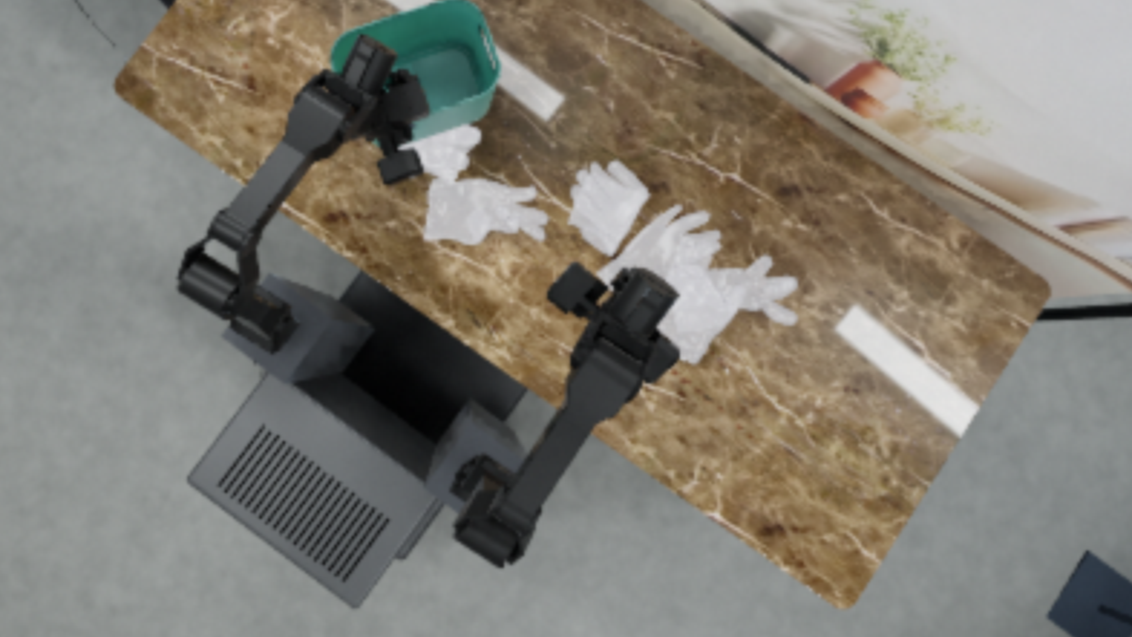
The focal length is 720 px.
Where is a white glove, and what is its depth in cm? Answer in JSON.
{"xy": [473, 203], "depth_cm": 128.7}
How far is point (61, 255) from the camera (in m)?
2.007
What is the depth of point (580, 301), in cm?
94.5
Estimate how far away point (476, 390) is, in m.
1.864
